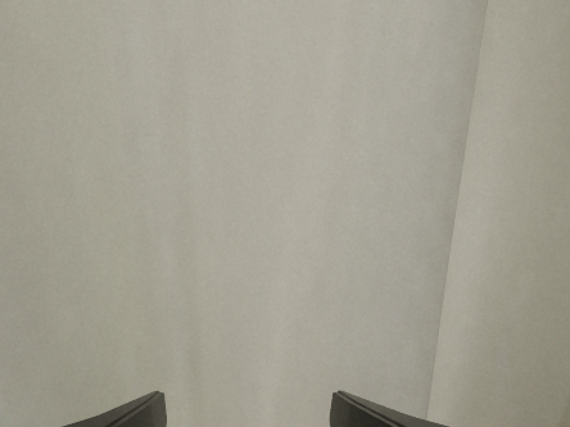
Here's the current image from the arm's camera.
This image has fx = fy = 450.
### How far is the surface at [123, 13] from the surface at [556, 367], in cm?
Around 26.4 cm.

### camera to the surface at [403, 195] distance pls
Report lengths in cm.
Around 14.4 cm.

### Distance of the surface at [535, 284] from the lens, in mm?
Around 250 mm.

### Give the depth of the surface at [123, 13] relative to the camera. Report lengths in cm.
Around 18.9 cm.

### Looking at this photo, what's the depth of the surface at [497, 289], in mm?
Around 279 mm.

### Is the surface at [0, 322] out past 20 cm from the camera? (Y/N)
N.

